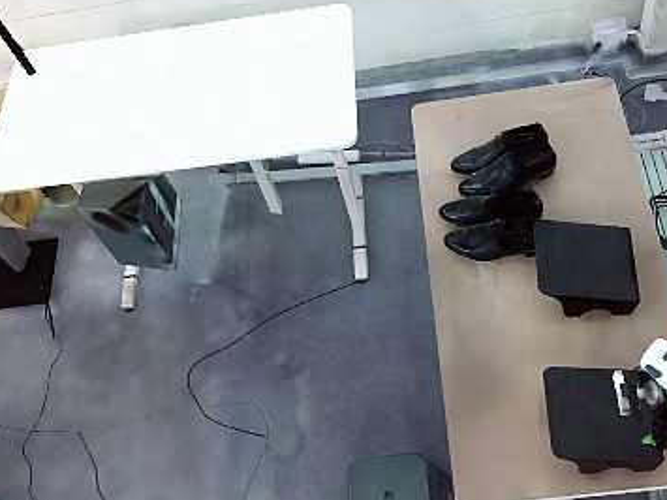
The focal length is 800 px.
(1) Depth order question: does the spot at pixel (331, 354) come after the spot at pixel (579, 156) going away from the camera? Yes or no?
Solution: Yes.
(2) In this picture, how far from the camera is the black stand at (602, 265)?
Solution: 1.93 meters.
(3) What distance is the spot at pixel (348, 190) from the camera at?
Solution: 3.06 meters.
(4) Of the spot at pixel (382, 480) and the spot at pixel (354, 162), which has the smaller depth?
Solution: The spot at pixel (382, 480).
